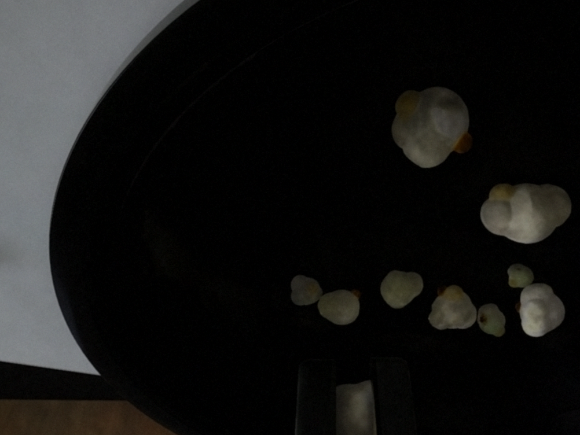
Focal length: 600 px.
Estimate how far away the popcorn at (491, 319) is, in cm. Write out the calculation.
Real span ≈ 1.0 cm
Endpoints: (491, 303), (491, 334)
Apparent span = 334 − 303 = 31 px
Depth = focal length × real span / apparent span = 600 × 1.0 / 31 = 19.4 cm
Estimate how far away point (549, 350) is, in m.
0.198
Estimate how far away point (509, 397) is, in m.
0.199
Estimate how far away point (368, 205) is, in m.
0.170
